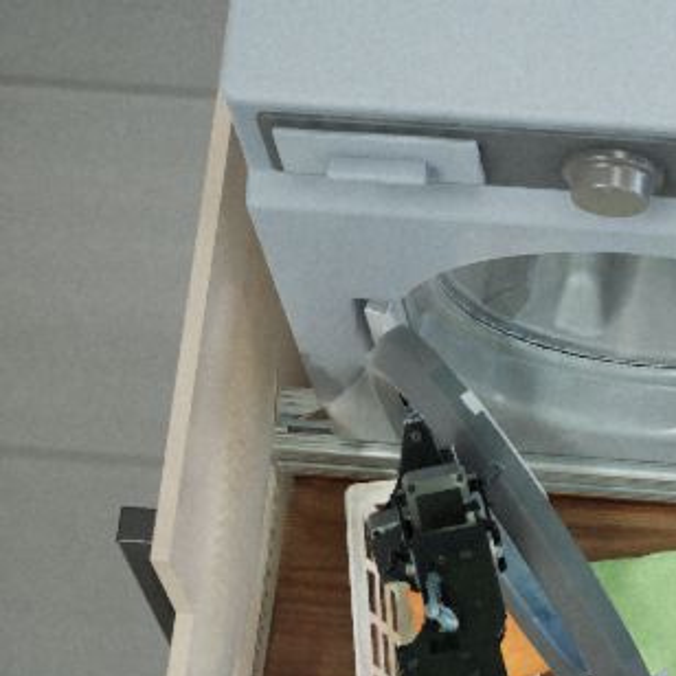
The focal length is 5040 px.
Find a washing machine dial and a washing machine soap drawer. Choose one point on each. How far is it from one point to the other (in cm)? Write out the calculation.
Washing machine dial: pixel (633, 189), depth ≈ 244.0 cm
Washing machine soap drawer: pixel (440, 154), depth ≈ 245.5 cm
Offset in the image plane ≈ 9.6 cm
Depth offset = 245.5 − 244.0 = 1.5 cm
Straight-line distance = √(offset in the image plane² + depth offset²) = √(9.6² + 1.5²) = 9.7 cm
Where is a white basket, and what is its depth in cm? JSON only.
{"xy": [358, 562], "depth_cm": 279.0}
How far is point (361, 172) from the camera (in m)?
2.46
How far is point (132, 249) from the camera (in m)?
3.87
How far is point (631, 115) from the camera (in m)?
2.41
